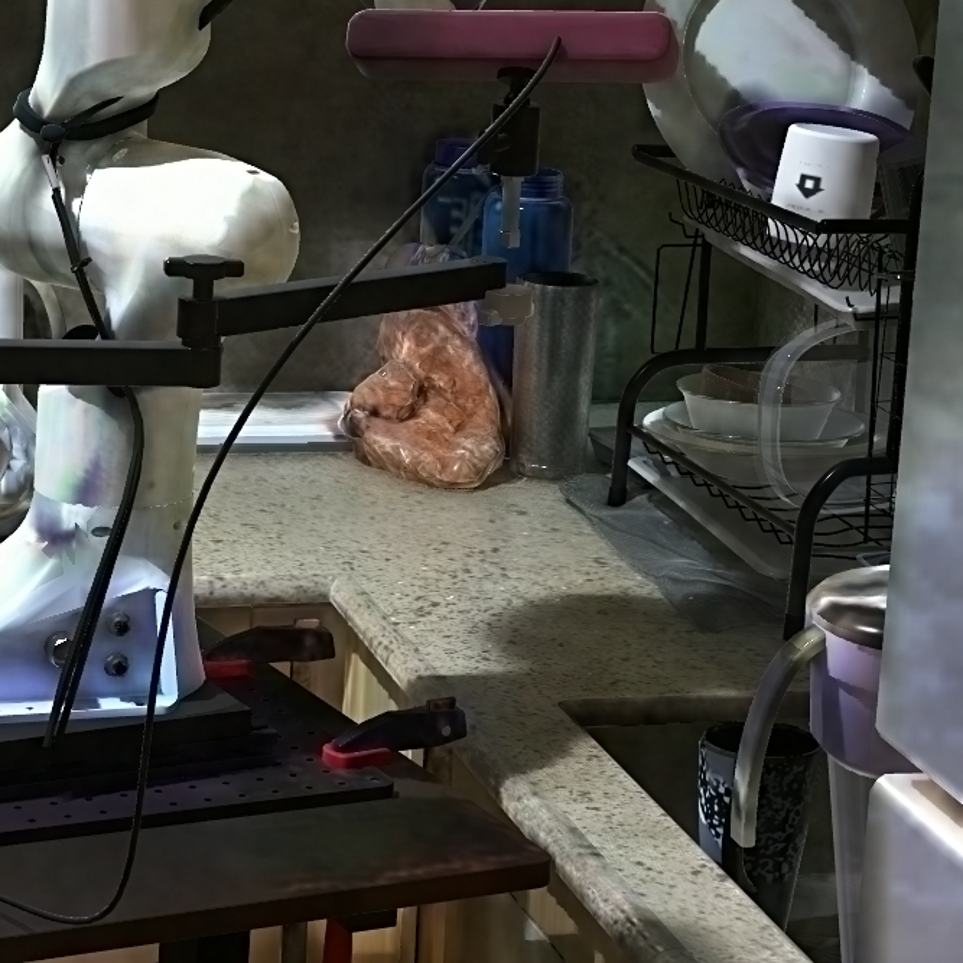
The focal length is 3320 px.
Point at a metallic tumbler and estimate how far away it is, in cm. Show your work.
Pixel: (539, 451)
Edges: (547, 480), (559, 271)
Span in pixels = √((559 − 547)² + (480 − 271)²) = 209 px
Physical span ≈ 20.1 cm
Distance = focal length × physical span / span in pixels = 3320 × 20.1 / 209 = 319.3 cm
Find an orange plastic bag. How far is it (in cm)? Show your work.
Pixel: (429, 425)
Edges: (342, 413), (496, 390)
Span in pixels = √((496 − 342)² + (413 − 390)²) = 156 px
Physical span ≈ 15.0 cm
Distance = focal length × physical span / span in pixels = 3320 × 15.0 / 156 = 319.2 cm
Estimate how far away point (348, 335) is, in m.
3.390
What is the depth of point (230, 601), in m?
2.765
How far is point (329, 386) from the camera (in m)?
3.397
